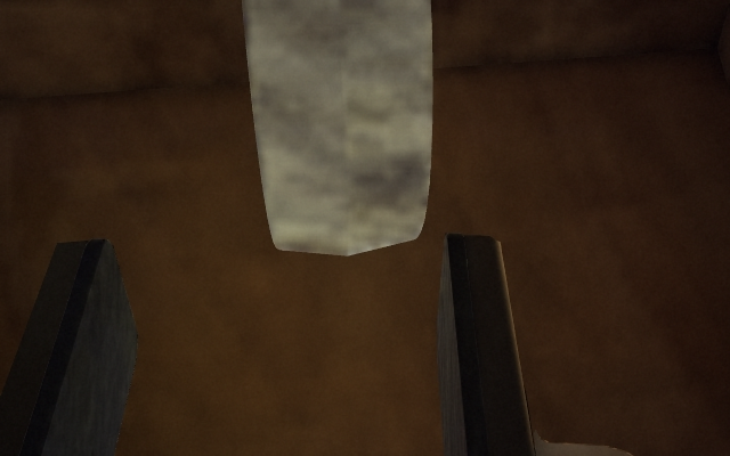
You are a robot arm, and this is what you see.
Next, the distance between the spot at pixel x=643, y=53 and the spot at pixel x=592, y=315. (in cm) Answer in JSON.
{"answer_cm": 7.5}
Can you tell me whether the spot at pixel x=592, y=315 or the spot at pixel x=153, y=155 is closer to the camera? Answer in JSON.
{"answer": "spot at pixel x=592, y=315"}
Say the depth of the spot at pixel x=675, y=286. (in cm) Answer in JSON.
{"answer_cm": 17.5}
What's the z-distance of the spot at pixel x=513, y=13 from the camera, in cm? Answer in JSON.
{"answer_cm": 20.4}
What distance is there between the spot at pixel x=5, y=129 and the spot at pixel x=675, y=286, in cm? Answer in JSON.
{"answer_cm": 16.5}
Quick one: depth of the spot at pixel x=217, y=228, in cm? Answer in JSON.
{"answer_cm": 19.8}
